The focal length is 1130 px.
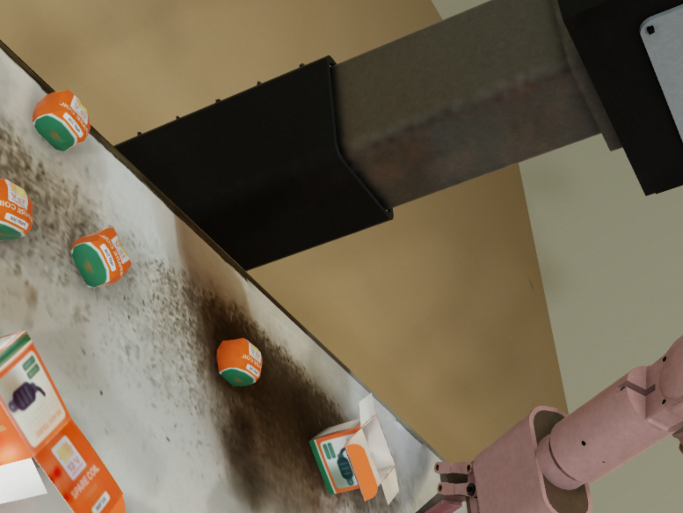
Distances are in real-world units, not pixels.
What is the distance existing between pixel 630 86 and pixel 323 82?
12.12 inches

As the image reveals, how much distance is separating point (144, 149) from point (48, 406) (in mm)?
710

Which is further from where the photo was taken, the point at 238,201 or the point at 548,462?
the point at 238,201

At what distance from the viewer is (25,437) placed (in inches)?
20.70

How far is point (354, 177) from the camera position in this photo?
3.712ft

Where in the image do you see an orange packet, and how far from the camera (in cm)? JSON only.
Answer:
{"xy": [107, 251], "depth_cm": 69.6}

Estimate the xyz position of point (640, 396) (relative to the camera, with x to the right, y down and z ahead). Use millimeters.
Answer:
(193, 90, 731)

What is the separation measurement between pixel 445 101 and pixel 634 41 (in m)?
0.186

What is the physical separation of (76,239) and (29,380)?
17.2cm

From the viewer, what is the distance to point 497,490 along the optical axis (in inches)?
32.97

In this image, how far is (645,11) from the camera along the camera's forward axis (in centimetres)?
95.1

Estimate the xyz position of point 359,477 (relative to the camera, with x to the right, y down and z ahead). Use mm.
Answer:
(14, 174, 883)

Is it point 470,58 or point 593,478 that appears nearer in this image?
point 593,478

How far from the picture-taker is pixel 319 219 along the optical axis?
1.186 meters

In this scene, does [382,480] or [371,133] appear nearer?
[382,480]

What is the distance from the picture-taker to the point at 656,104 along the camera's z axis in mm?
1050

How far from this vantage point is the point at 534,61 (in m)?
1.053

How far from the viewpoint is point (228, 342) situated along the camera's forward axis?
2.747 feet
